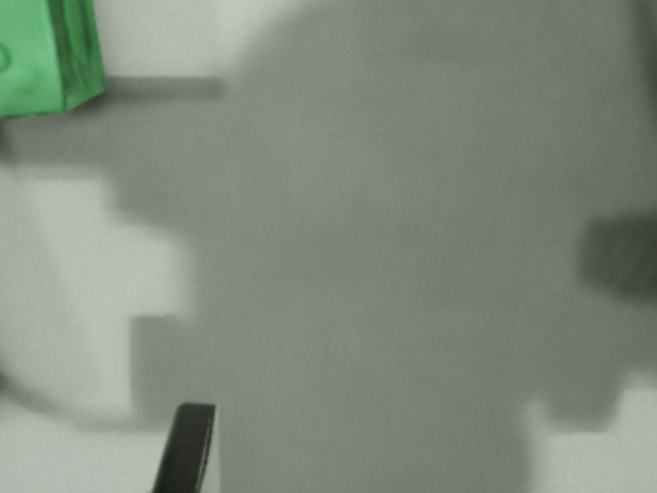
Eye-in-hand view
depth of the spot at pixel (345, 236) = 0.302 meters
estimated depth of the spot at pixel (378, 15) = 0.283 meters
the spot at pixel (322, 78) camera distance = 0.287 meters
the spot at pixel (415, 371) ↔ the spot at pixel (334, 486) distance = 0.051 meters
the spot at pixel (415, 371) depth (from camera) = 0.316 meters
